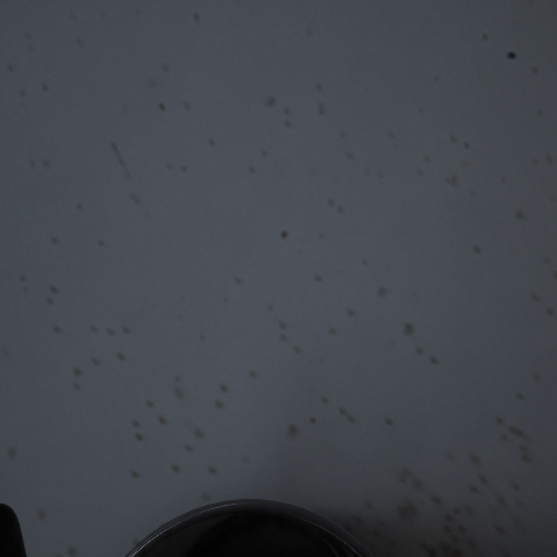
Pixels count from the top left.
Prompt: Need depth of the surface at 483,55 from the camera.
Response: about 255 millimeters

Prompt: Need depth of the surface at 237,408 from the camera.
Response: about 207 millimeters

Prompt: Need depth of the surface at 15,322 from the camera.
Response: about 220 millimeters

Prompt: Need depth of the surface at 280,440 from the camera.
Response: about 203 millimeters

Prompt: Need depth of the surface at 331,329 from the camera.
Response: about 216 millimeters

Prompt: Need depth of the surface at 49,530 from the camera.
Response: about 196 millimeters

